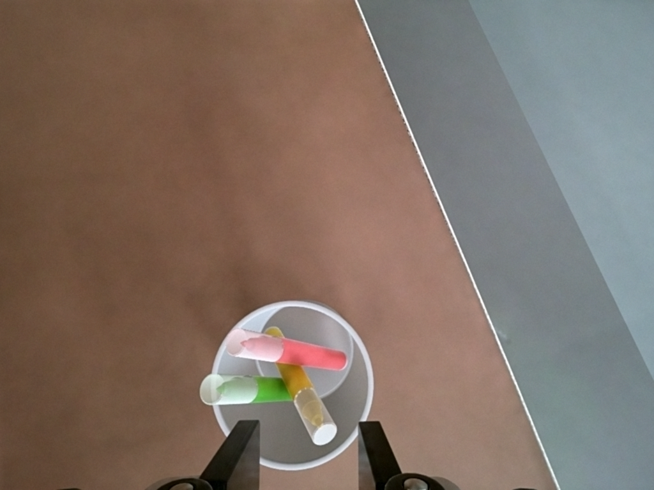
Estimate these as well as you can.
Measured sideways from the fingers, the position of the green marker near (263, 386) is 1.3 in left.
In the photo, the point at (352, 201) is found to the right of the gripper.
For the fingers to line up with the yellow marker near (301, 395), the hand should shift 0.4 in left.
The along-axis distance from the fingertips to the yellow marker near (301, 395) works out to 3.8 in.
Relative to the gripper, the point at (389, 400) is on the right.
For a straight-on approach to the point at (328, 6), shift the end effector 0.3 in right and 12.4 in up.
For the fingertips to be even with the red marker near (320, 356), the arm must advance 5.1 in.
